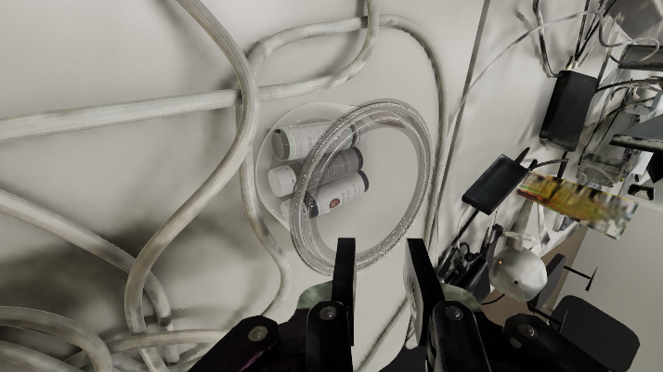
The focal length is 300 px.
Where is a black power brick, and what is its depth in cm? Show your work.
Position in the image: (577, 100)
Edges: (555, 149), (579, 72)
Span in pixels = √((579 − 555)² + (149 − 72)²) = 81 px
Real span ≈ 14.3 cm
Distance = focal length × real span / span in pixels = 300 × 14.3 / 81 = 53.0 cm
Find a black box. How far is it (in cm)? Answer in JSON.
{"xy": [487, 188], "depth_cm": 45.3}
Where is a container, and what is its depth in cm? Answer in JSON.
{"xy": [272, 188], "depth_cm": 20.3}
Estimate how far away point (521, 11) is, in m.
0.39
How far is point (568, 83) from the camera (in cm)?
51.8
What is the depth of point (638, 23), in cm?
72.5
